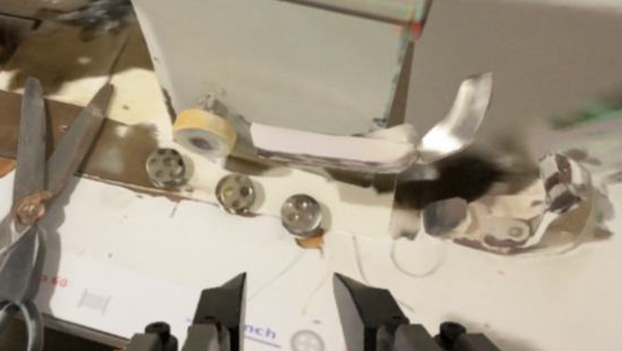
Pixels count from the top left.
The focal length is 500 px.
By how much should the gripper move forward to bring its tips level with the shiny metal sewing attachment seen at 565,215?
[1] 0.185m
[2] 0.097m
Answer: 2
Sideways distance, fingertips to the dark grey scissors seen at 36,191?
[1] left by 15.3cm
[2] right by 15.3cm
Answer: 1
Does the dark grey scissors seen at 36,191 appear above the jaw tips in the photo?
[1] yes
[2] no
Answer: 1
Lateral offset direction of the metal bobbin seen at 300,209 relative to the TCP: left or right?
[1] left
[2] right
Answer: 2
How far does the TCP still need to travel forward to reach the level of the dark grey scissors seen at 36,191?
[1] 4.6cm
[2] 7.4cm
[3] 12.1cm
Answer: 3
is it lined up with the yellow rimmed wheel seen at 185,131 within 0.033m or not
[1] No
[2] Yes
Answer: 1
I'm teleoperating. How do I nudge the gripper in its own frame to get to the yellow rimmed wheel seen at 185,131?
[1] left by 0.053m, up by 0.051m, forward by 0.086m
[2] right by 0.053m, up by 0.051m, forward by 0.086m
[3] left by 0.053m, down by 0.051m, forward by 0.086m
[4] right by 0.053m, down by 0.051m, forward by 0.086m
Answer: 1
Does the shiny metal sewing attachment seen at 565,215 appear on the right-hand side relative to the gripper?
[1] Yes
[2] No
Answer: 1
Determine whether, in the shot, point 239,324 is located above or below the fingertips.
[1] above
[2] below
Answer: 2
